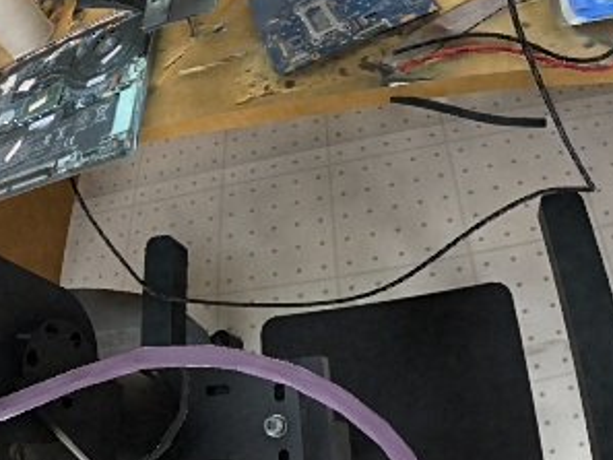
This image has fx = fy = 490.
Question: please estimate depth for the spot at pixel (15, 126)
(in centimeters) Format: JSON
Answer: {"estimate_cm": 49.1}

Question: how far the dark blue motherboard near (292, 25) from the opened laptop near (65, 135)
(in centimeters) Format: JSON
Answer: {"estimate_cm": 25.1}

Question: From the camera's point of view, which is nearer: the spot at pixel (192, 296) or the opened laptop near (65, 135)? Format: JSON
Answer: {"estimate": "opened laptop near (65, 135)"}

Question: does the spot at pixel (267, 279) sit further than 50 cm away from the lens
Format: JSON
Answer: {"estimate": true}

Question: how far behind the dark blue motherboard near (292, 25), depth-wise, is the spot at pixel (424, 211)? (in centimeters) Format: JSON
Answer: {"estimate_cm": 70.9}

